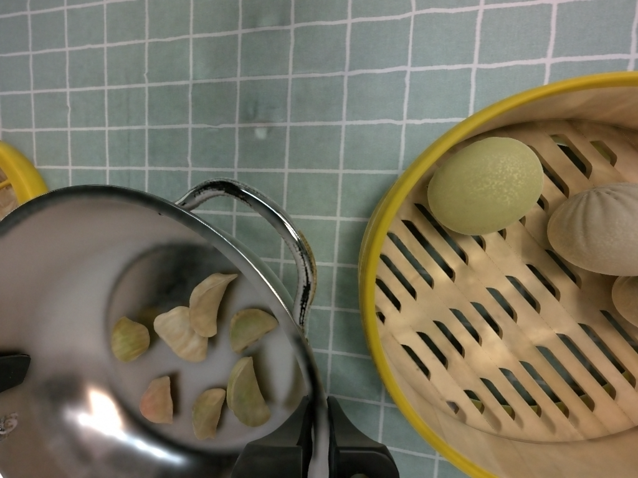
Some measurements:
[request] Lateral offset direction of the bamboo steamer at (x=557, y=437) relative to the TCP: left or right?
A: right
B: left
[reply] A
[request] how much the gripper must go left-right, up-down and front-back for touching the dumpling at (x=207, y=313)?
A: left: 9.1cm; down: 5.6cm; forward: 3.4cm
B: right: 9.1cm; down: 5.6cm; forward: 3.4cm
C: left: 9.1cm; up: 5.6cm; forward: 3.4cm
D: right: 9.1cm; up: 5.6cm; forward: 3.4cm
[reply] C
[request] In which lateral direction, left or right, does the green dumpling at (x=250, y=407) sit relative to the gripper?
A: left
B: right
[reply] A
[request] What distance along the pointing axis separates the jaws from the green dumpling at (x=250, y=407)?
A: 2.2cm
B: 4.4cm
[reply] B
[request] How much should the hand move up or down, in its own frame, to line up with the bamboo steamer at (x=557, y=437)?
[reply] down: 1.8cm
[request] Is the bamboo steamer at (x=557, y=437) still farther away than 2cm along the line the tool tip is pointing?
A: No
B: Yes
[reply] A
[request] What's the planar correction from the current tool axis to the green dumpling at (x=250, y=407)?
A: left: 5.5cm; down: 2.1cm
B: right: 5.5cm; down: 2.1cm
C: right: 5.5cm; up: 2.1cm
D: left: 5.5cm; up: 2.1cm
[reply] A
